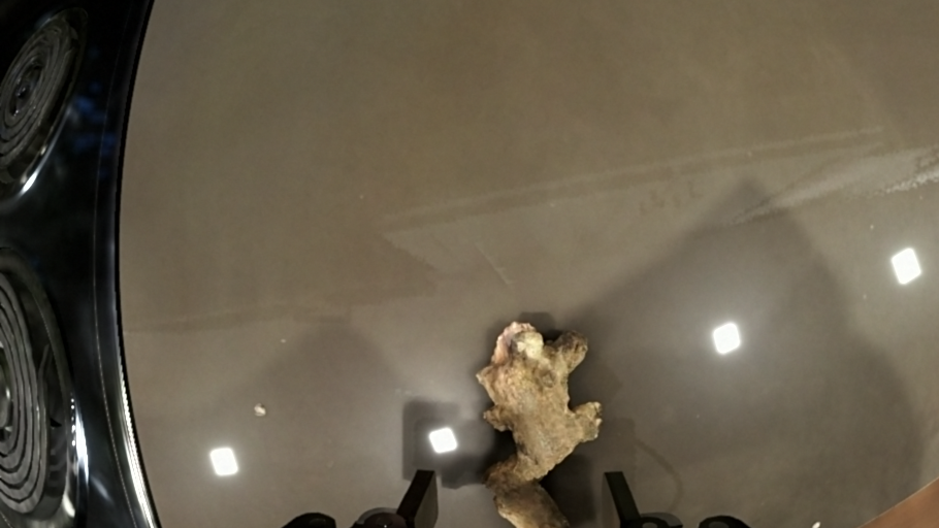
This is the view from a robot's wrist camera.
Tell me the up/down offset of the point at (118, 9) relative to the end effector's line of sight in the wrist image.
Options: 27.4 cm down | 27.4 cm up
27.4 cm up
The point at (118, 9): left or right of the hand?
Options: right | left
left
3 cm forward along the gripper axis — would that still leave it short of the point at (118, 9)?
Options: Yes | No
Yes
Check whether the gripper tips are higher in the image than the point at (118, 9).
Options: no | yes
no
